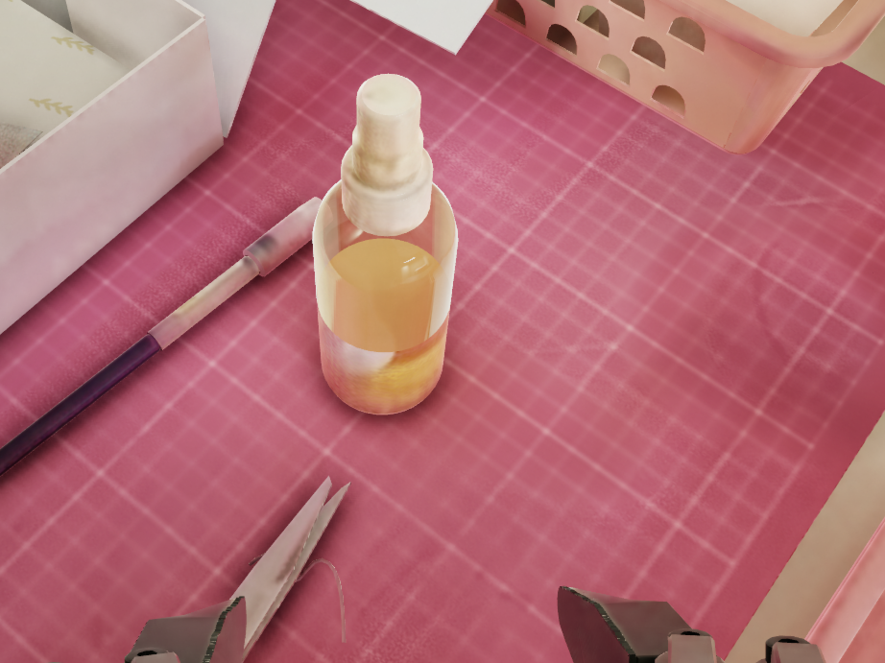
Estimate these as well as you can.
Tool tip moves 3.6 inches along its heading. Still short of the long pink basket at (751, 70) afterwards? yes
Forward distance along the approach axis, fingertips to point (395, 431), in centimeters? 14.2 centimeters
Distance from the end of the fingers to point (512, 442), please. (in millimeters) 146 millimeters
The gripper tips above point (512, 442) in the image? no
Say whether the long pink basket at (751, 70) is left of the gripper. no
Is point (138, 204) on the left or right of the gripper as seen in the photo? left
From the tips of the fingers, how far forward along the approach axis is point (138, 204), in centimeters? 18.2 centimeters
